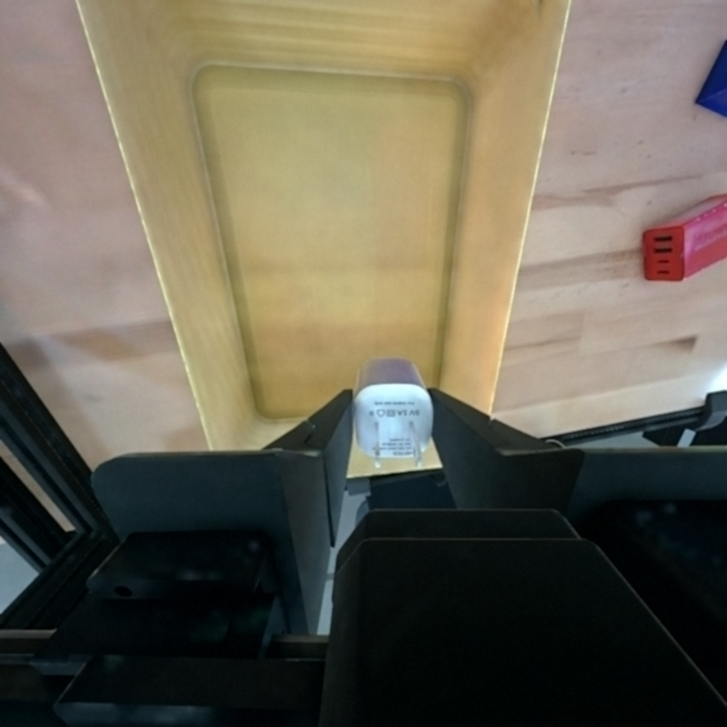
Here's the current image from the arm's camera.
* **depth at pixel 557,252 (cm):** 19.9
* **the red adapter at 688,245 range from camera (cm):** 18.2
* **the red adapter at 688,245 to pixel 139,70 dist (cm):** 34.9
* **pixel 692,354 z distance from camera (cm):** 25.4
* **line length pixel 611,317 to pixel 692,354 (cm):** 12.0
